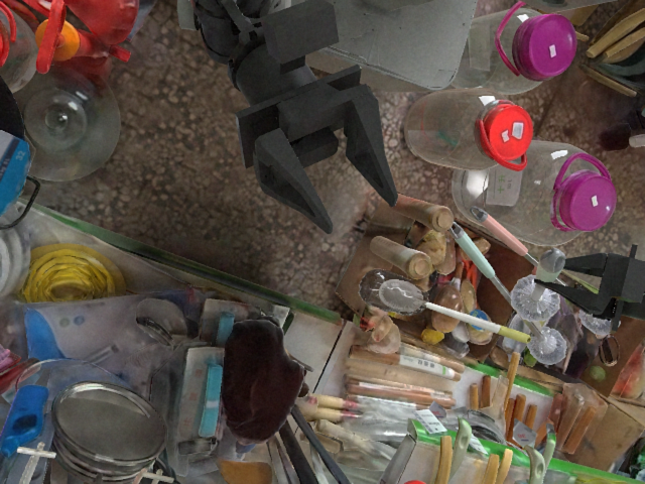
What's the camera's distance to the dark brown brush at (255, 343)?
Roughly 97.2 cm from the viewpoint.

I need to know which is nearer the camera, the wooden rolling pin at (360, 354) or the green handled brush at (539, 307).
The green handled brush sits closer.

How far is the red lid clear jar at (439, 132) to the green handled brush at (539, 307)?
Around 41.5 cm.

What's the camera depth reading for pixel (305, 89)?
41.6 cm, roughly.

